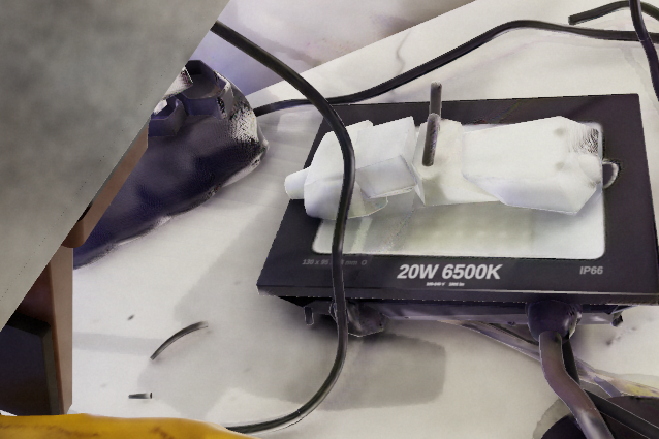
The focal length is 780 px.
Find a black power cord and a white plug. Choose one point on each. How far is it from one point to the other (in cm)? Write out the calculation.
Black power cord: at (302, 85), depth ≈ 23.3 cm
White plug: at (502, 161), depth ≈ 23.9 cm
Gap across the image ≈ 6.5 cm
Depth gap = 23.9 − 23.3 = 0.6 cm
Straight-line distance = √(gap across the image² + depth gap²) = √(6.5² + 0.6²) = 6.5 cm
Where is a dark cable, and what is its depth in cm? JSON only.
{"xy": [558, 373], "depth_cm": 20.6}
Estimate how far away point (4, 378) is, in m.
0.152
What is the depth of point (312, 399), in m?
0.229
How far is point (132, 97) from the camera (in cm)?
11.3
